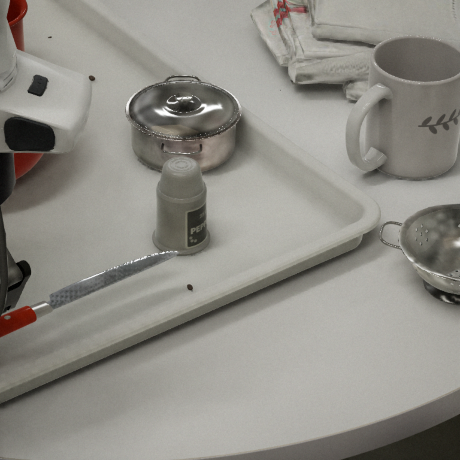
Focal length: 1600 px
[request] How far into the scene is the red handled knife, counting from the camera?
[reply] 1.13 metres
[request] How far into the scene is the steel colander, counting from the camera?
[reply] 1.26 metres
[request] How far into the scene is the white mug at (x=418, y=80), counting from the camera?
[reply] 1.39 metres
